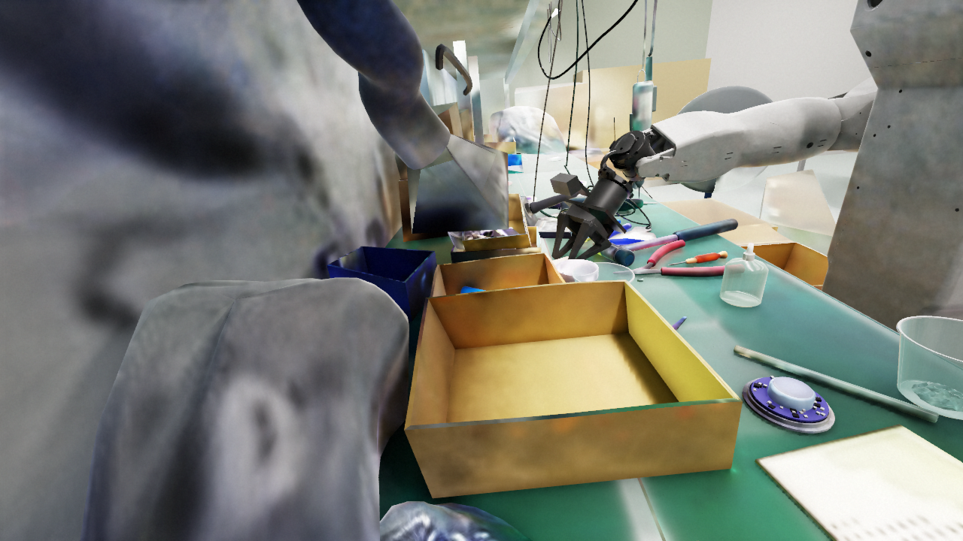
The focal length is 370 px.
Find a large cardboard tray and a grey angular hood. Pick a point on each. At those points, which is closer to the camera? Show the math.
Large cardboard tray: at (561, 393), depth ~ 35.8 cm
Grey angular hood: at (459, 185), depth ~ 50.6 cm
Compare the depths: 35.8 < 50.6
Answer: large cardboard tray
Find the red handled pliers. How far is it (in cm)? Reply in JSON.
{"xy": [666, 248], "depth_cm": 63.8}
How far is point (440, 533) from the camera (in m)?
0.22
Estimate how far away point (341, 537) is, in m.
0.18
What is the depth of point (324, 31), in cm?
25.9
